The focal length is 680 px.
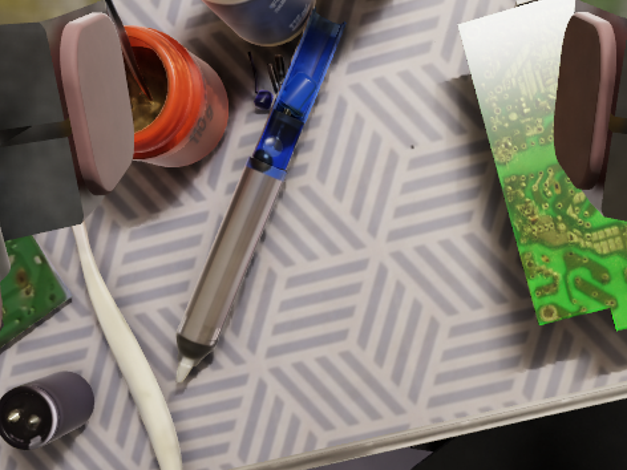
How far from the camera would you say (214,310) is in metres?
0.366

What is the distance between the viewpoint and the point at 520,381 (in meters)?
0.356

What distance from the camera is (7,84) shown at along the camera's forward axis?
109 millimetres

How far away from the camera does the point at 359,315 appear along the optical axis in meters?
0.373

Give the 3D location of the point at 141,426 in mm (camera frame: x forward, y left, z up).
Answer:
(397, 97, -110)

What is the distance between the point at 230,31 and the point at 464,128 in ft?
0.457

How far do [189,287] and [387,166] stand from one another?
0.426ft

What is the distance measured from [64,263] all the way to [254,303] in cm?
11.3

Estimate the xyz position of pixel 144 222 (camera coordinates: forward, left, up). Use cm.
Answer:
(39.6, 9.4, 0.7)

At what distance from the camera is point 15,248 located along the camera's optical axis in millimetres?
405

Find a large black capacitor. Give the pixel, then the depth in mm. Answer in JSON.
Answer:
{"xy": [49, 420], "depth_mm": 363}

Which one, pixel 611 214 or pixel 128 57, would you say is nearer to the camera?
pixel 611 214

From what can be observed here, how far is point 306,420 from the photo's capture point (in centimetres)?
37.9

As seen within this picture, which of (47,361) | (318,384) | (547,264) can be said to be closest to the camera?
(547,264)

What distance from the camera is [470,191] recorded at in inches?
14.19

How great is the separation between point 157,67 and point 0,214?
0.248 m

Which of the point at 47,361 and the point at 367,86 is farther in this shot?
the point at 47,361

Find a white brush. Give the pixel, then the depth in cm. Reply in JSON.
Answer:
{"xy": [168, 438], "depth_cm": 38.3}

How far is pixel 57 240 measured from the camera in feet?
1.332
